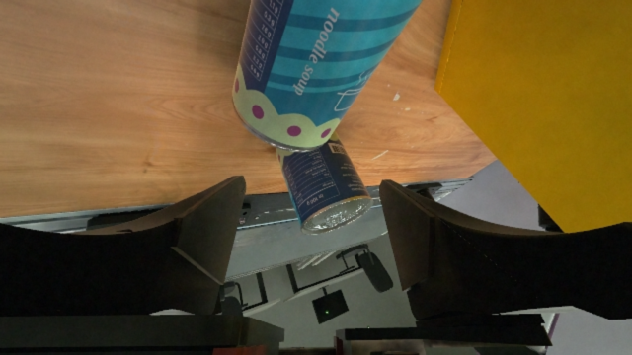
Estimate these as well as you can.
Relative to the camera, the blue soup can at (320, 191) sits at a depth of 22.6 cm.
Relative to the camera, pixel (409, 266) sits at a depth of 11.1 cm.
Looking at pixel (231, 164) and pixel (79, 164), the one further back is pixel (231, 164).
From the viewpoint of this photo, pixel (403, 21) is 11.4 cm away.
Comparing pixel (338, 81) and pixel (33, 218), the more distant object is pixel (33, 218).
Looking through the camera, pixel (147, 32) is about 14.8 cm away.
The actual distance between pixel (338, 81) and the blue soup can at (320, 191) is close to 12.0 cm.
